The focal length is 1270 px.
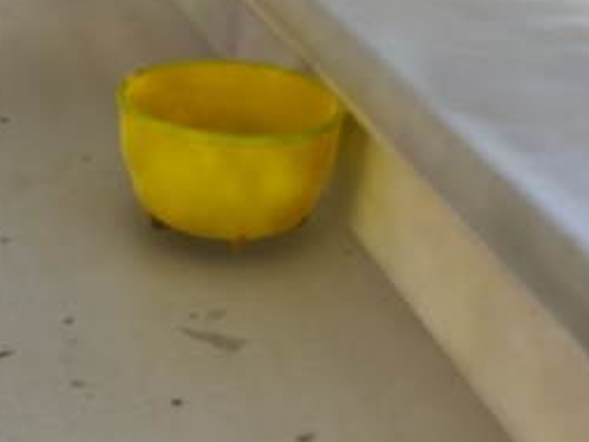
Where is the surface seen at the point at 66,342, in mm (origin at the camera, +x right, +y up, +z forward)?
(-51, -27, 282)

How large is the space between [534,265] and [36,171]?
0.206 metres

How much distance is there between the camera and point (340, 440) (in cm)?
25.6

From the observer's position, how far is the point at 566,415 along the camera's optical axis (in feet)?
0.787

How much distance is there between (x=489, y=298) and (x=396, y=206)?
54mm

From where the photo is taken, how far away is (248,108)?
36.1cm

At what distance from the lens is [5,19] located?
1.609 ft

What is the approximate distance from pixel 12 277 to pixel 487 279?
0.115 m

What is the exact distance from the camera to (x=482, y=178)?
0.676 feet

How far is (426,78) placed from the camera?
24.0 centimetres

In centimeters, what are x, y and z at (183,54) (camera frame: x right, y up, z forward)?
(-4.1, 6.1, 47.0)

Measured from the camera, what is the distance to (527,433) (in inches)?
10.06

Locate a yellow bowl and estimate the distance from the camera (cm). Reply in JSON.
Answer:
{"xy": [251, 171], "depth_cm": 31.0}

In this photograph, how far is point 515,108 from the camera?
0.229 meters
